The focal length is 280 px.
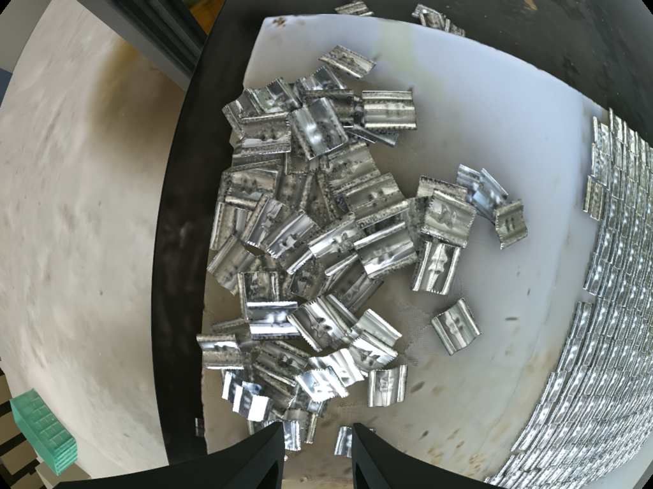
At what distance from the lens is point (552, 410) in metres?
0.089

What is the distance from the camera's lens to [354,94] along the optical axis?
89 millimetres

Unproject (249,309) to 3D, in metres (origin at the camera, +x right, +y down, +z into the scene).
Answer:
(-0.027, 0.023, 0.091)

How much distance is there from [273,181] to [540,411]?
0.161m

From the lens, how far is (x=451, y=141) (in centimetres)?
9.0

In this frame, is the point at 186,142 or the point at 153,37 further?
the point at 153,37

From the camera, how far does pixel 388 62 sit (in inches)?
3.55

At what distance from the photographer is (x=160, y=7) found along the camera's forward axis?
0.900ft

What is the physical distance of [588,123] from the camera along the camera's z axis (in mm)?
83

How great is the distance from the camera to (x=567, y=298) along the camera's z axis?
8.8 centimetres

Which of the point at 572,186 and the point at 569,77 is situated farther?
the point at 569,77

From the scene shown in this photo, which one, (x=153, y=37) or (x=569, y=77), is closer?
(x=569, y=77)

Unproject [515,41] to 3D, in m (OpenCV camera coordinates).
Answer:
(0.118, -0.127, 0.109)

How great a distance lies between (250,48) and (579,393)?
26.0 centimetres

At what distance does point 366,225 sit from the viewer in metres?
0.084

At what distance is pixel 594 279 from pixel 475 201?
0.271 ft

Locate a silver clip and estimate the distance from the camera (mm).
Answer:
[444, 256], 86 mm

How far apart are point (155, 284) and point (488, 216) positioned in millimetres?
159
